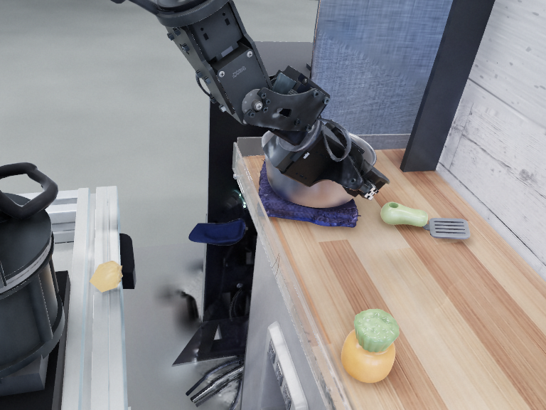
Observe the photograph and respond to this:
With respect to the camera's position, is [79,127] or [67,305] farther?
[79,127]

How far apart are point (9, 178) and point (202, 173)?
22.01 inches

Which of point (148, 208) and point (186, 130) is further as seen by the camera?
point (186, 130)

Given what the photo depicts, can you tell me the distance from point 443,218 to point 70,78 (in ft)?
6.237

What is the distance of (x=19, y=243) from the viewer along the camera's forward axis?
28.3 cm

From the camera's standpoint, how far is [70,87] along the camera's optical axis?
1.941m

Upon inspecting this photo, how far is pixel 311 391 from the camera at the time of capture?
0.442 meters

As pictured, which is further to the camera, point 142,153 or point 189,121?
point 189,121

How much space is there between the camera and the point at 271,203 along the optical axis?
0.485 meters

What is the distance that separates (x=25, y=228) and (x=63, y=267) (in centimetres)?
19.5

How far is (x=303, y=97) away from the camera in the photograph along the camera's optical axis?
33.8 centimetres

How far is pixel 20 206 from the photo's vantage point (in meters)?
0.297

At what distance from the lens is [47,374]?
0.322 meters

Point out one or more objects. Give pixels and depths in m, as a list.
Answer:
- spatula (391,211): 0.494 m
- toy (370,356): 0.336 m

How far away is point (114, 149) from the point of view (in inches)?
62.31

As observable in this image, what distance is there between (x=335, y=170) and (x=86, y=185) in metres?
1.173

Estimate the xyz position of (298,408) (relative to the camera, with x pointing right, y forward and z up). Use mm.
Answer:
(25, 457, -193)

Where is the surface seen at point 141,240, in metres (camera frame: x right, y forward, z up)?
(-0.338, 1.231, -0.092)
